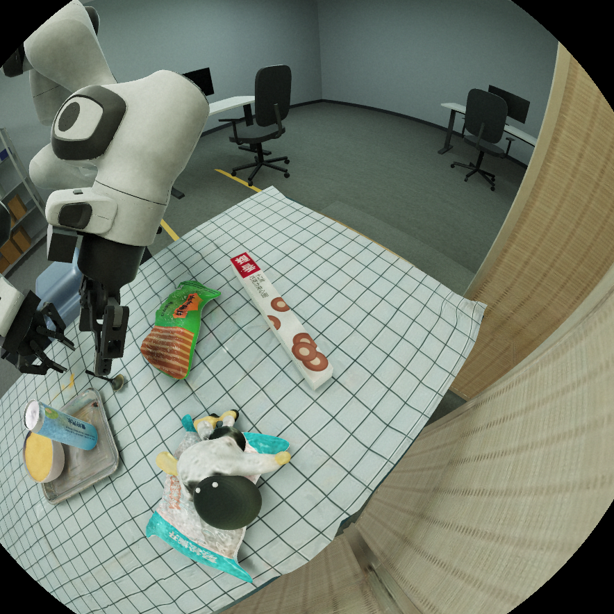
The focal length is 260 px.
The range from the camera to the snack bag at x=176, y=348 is 393 mm.
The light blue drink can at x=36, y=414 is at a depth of 204 mm.
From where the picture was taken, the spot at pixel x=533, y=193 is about 380 mm away.
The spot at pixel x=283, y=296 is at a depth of 500 mm.
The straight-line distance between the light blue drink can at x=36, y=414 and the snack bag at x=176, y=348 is 272 mm.
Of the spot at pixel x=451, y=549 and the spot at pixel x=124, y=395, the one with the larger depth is the spot at pixel x=124, y=395.
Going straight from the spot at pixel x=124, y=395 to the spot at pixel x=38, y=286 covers 617 mm.
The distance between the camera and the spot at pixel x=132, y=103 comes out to 146 mm.
